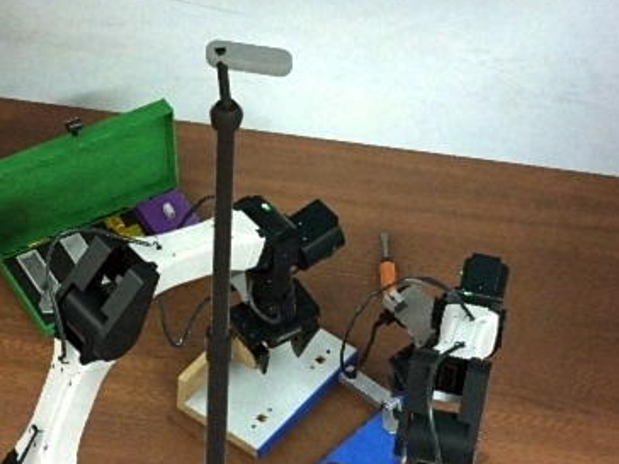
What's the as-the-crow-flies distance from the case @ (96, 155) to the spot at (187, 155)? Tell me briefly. Roughly 0.2 m.
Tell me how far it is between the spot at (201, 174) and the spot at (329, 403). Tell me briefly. 0.4 m
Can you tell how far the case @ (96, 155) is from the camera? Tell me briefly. Maybe 4.6 m.
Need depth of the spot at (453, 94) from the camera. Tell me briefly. It's roughly 4.7 m from the lens.
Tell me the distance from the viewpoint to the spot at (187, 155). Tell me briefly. 4.7 m.
